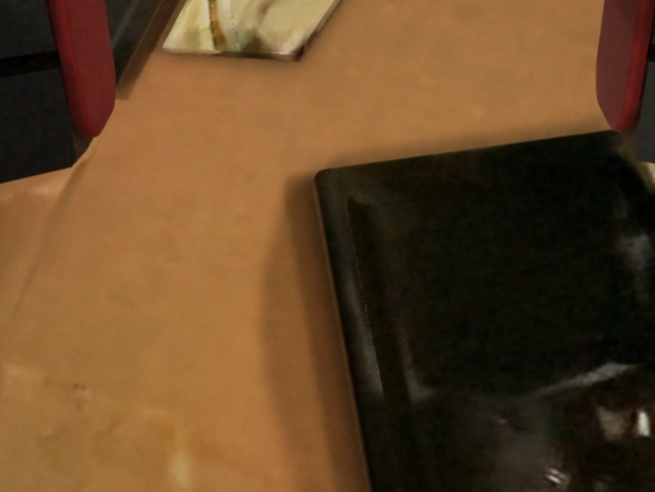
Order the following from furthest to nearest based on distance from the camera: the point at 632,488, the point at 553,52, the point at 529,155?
the point at 553,52 → the point at 529,155 → the point at 632,488

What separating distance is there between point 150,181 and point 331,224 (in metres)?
0.08

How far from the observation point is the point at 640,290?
283 mm

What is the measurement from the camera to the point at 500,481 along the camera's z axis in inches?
10.69

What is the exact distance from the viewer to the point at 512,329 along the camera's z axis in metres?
0.28

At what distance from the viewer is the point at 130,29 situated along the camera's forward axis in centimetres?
32.2

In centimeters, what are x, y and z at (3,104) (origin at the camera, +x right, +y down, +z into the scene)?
(-5.2, -2.3, 12.9)

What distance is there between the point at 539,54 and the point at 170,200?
16.2 cm

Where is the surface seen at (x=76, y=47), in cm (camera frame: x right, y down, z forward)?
(-4.2, -3.3, 13.3)

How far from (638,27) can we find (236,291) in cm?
20.6

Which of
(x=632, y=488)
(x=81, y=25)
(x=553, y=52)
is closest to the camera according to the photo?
(x=81, y=25)

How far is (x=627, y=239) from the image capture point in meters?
0.29

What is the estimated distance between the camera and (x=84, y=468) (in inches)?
11.59

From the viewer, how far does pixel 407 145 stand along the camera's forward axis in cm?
31.2

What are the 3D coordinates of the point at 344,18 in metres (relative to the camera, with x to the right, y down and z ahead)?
(0.007, -0.097, 0.331)

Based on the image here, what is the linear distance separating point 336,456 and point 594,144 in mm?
151

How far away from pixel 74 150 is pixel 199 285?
0.568 feet

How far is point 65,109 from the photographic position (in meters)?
0.13

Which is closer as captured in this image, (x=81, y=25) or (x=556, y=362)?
(x=81, y=25)

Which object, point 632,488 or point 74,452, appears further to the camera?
point 74,452

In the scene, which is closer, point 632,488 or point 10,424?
point 632,488

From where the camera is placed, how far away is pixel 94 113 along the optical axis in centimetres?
14.3

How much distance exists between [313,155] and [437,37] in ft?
0.24
